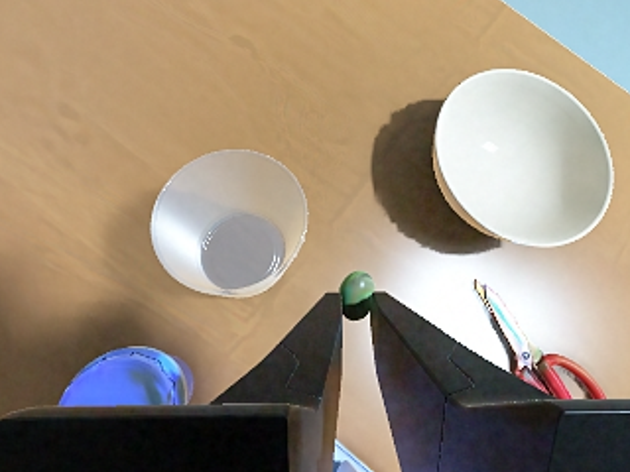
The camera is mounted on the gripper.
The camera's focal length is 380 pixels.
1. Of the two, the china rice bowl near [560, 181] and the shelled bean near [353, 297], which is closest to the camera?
shelled bean
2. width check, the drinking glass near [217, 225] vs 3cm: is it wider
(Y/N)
Y
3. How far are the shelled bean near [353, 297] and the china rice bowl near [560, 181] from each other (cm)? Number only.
29.2
